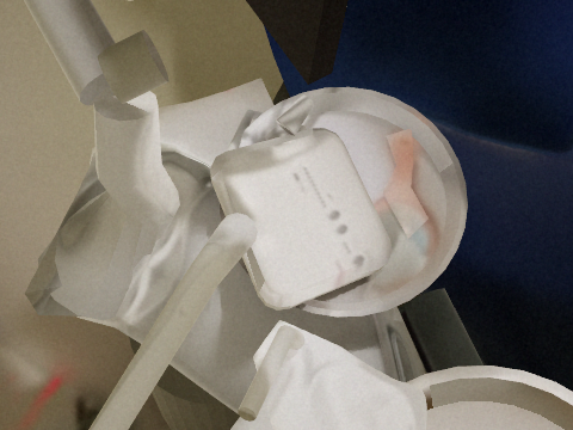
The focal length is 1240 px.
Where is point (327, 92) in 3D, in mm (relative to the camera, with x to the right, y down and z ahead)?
(39, -117, 1194)

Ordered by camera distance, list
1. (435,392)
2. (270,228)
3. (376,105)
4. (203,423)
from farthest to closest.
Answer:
(203,423) → (376,105) → (270,228) → (435,392)

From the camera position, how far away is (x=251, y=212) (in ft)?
3.661

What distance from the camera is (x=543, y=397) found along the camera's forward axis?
3.361ft

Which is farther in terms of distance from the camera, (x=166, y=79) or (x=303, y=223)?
(x=303, y=223)

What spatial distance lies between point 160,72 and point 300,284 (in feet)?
0.736

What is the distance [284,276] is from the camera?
1.094 metres

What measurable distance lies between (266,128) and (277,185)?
0.081 metres

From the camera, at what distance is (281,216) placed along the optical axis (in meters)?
1.118

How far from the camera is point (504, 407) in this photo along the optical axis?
3.417ft

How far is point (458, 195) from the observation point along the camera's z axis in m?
1.156

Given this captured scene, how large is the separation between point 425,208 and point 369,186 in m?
0.056

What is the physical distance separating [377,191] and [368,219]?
5.2 centimetres

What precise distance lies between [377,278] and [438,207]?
0.092 m

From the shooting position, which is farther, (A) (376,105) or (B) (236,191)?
(A) (376,105)

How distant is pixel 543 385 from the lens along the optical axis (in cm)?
102.2

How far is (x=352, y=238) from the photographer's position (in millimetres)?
1120

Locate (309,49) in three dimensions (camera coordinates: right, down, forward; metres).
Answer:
(0.017, -0.122, 0.921)

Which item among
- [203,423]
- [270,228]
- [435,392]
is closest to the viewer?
[435,392]

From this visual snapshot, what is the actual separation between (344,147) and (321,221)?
0.085 metres

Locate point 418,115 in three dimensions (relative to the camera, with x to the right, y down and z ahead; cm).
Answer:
(12.5, -9.5, 118.4)

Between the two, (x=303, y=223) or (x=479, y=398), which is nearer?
(x=479, y=398)

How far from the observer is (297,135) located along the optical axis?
1.162 metres
